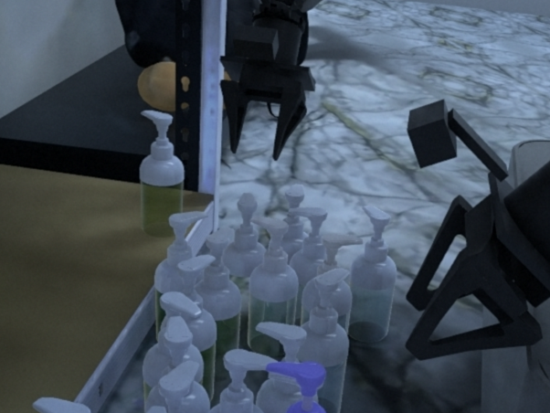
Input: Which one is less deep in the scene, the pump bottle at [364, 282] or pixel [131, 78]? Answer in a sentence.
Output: Of the pump bottle at [364, 282] and pixel [131, 78], the camera is closer to the pump bottle at [364, 282].
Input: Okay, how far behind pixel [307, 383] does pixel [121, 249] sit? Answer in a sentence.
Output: From the viewpoint, pixel [121, 249] is farther than pixel [307, 383] by approximately 473 mm.
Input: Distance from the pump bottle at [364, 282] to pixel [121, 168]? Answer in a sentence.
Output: The direct distance between pixel [121, 168] and the pump bottle at [364, 282] works out to 479 mm.
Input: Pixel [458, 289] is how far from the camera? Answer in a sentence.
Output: As far as I can tell, pixel [458, 289] is 455 mm from the camera.
